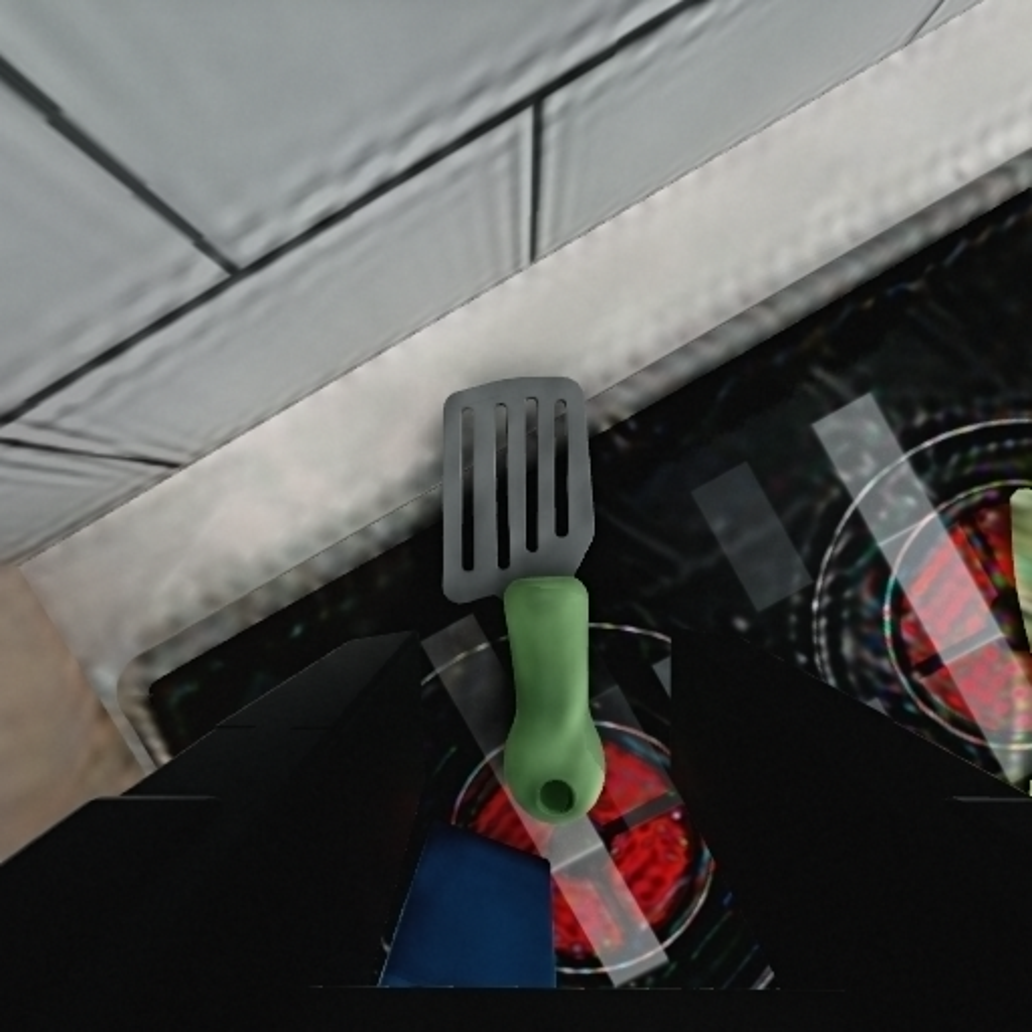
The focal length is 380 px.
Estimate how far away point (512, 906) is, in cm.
7.5
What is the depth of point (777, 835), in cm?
3.7
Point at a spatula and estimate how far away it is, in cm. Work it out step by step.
Pixel: (549, 692)
Opposite edges: (510, 379), (529, 814)
Size in pixels = sqrt((529 - 510)**2 + (814 - 379)**2) = 435 px
Actual size ~ 8.6 cm
Depth = focal length * actual size / size in pixels = 380 * 8.6 / 435 = 7.5 cm
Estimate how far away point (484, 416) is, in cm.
8.0
